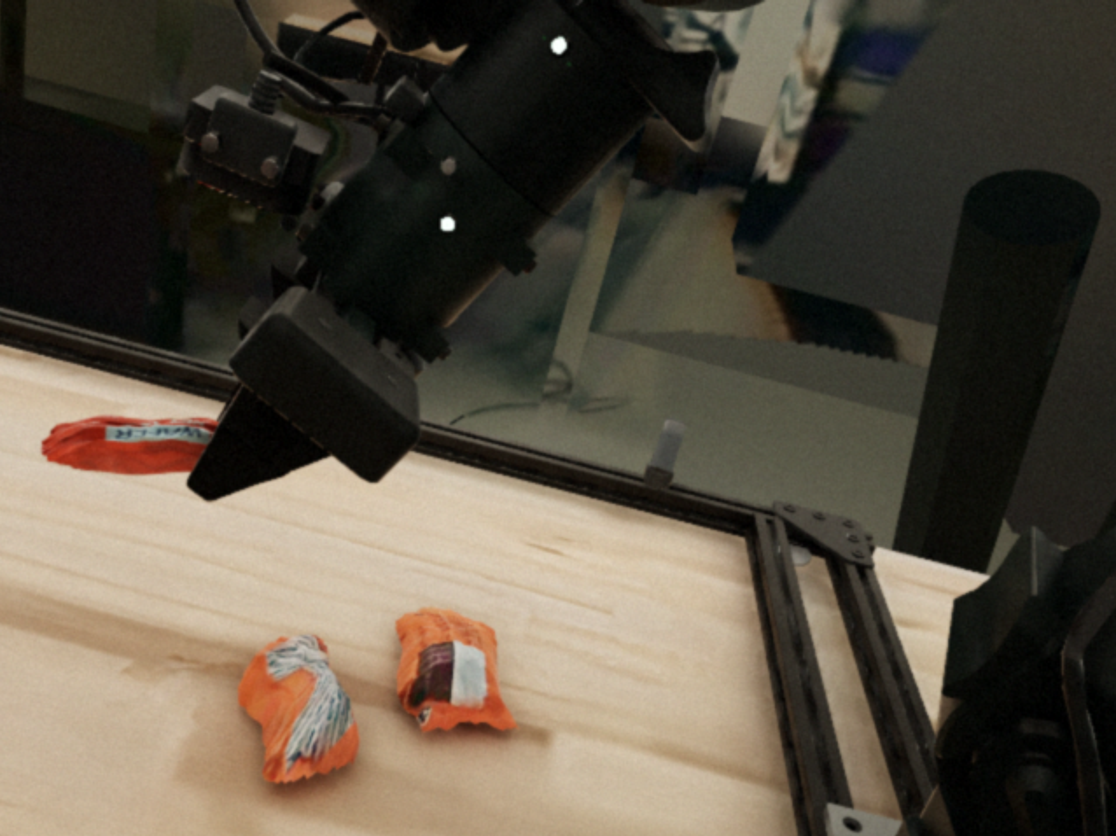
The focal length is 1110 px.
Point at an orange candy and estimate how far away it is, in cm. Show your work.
Pixel: (284, 667)
Endpoints: (257, 720), (344, 691)
Size in the image = √((344 - 257)² + (720 - 691)²) = 92 px
Actual size ≈ 4.0 cm
Depth = focal length · actual size / size in the image = 1110 · 4.0 / 92 = 48.3 cm
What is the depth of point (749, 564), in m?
0.705
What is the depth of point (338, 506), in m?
0.659
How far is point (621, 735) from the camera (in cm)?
53.3
